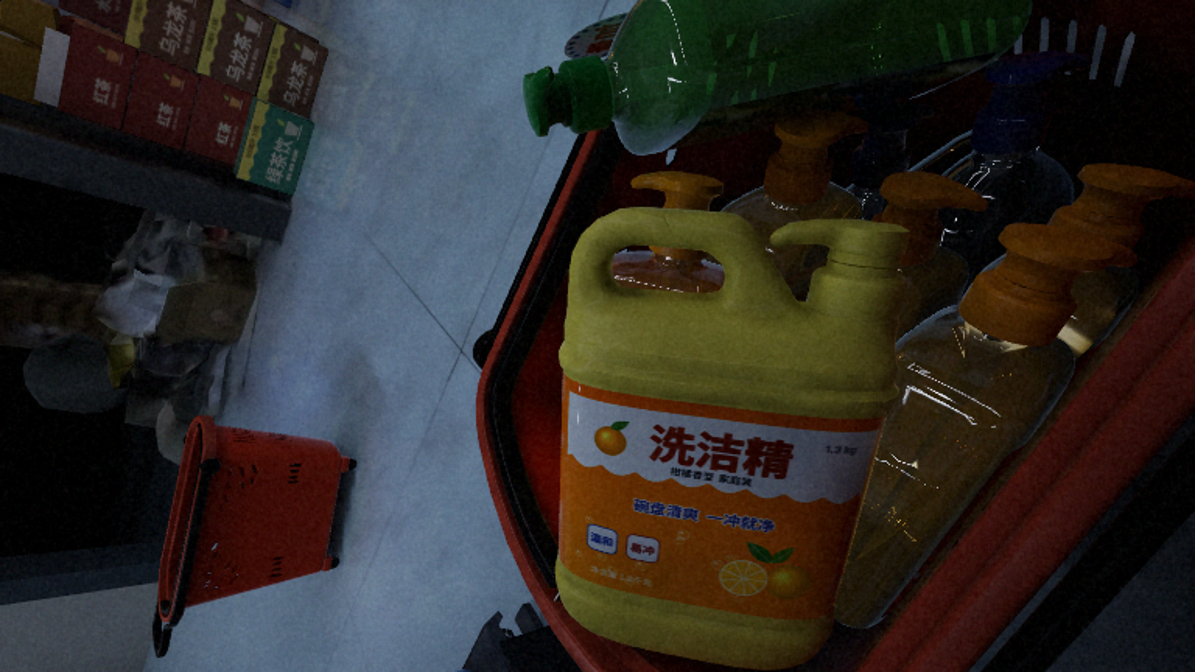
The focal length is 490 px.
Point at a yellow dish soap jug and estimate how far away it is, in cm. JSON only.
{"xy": [710, 428], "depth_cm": 20.5}
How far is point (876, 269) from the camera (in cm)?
19.5
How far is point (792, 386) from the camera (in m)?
0.195
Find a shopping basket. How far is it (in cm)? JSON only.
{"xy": [251, 497], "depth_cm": 123.9}
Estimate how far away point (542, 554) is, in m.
0.306
